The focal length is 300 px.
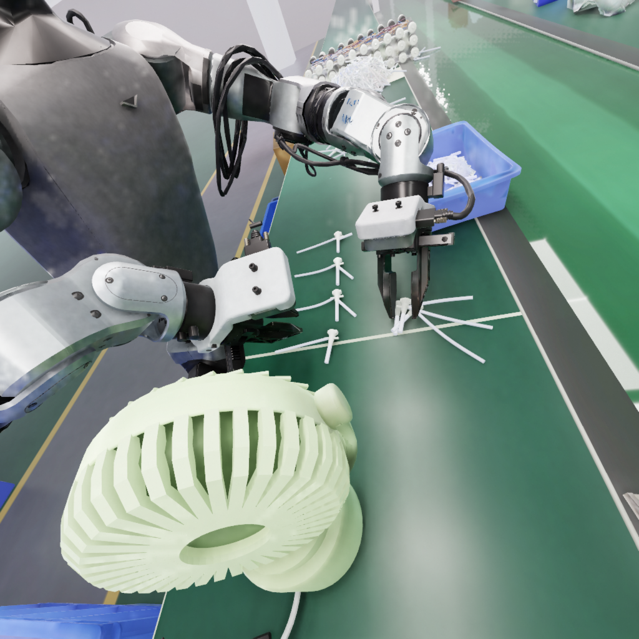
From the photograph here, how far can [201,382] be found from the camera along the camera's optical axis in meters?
0.133

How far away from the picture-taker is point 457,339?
318mm

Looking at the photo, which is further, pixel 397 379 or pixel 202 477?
pixel 397 379

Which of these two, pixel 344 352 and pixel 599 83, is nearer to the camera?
pixel 344 352

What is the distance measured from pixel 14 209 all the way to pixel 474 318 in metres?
0.413

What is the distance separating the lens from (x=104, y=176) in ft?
0.827

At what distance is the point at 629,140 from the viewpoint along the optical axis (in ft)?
1.393

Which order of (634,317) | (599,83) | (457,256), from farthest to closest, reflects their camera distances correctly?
(599,83), (457,256), (634,317)

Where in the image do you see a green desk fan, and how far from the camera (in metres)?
(244, 442), 0.115 metres

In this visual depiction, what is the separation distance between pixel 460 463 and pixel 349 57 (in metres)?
1.302

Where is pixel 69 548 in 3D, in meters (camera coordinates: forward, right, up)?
(0.113, -0.095, -0.087)

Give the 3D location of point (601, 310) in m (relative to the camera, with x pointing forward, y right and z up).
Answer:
(0.290, 0.275, 0.009)

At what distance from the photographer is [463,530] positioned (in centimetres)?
22.0

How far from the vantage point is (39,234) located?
0.900 ft

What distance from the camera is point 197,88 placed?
36.4 cm

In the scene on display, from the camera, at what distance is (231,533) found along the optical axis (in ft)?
0.488

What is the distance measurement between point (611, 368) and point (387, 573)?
0.251 m

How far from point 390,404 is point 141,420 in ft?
0.764
